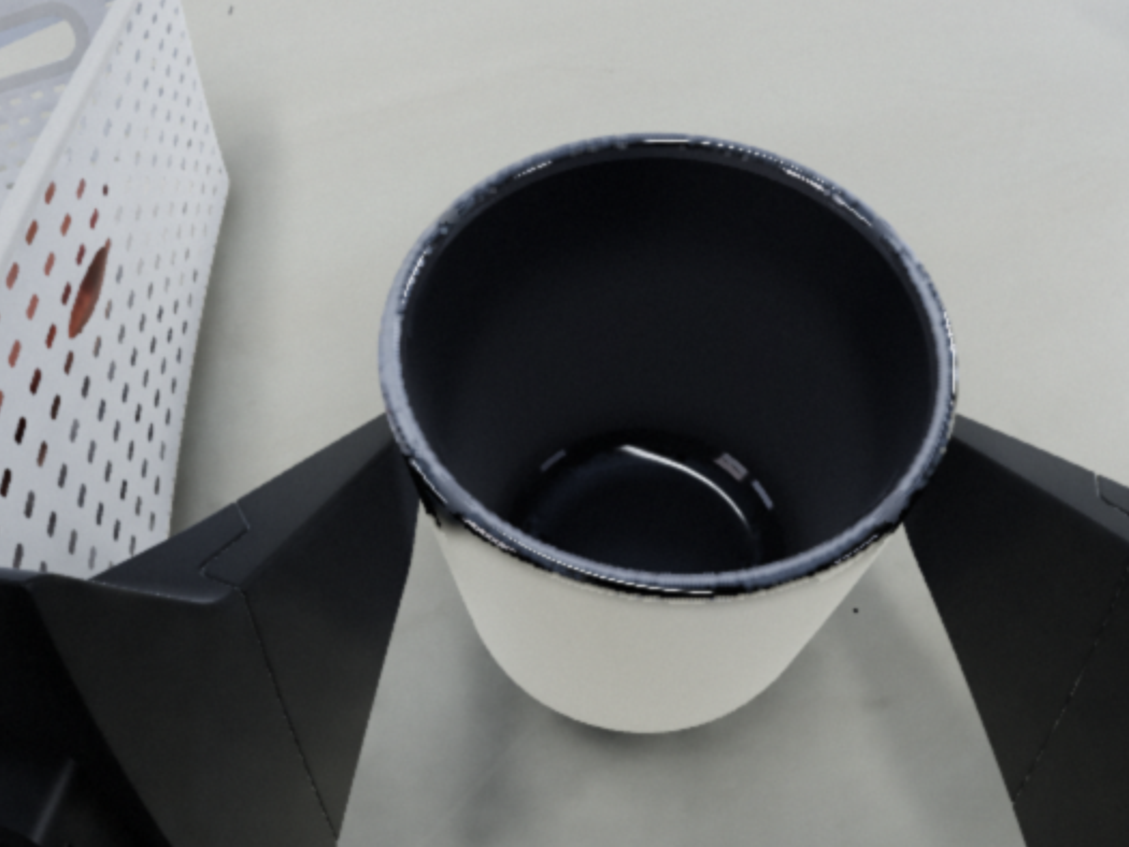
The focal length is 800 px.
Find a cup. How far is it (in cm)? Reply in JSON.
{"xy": [590, 474], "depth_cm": 16.1}
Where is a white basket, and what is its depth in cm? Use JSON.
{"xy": [136, 388], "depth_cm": 15.5}
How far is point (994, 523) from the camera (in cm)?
8.0
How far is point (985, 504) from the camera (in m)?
0.082
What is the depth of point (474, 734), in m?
0.143
